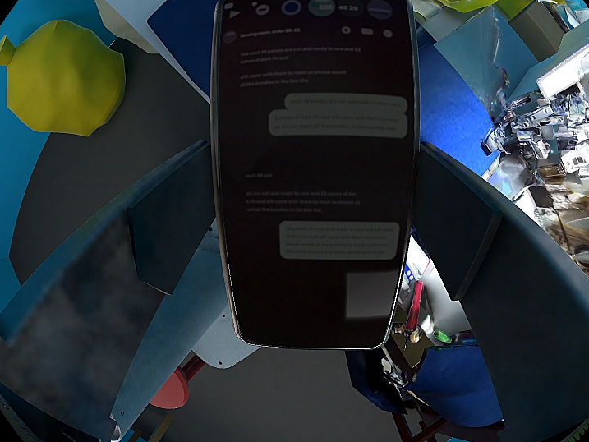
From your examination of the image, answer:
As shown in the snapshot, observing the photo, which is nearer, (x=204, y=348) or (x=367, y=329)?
(x=367, y=329)

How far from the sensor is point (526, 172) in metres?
0.125

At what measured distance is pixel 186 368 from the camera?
856 millimetres

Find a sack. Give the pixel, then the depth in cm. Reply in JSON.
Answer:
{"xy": [89, 89], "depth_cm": 69.2}

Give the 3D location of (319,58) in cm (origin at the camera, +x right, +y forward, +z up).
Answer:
(0.8, 7.1, 5.5)

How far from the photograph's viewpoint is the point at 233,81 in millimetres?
76

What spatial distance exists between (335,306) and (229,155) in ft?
0.244

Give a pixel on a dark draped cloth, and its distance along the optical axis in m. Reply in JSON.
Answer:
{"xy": [362, 366], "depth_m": 0.721}

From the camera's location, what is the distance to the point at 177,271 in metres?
0.065

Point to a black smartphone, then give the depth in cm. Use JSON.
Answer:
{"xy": [336, 72], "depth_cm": 7.2}

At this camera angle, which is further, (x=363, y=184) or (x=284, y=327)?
(x=284, y=327)

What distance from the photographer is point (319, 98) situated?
76 millimetres

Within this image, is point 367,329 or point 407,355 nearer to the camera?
point 367,329

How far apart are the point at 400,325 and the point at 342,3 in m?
0.311

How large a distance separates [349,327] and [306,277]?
34mm

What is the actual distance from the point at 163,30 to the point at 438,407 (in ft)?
2.091

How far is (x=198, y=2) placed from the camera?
189mm

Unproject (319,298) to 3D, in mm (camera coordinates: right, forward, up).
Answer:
(10, 100, -33)

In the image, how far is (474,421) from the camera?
0.205 meters

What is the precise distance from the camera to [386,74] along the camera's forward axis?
2.76 inches
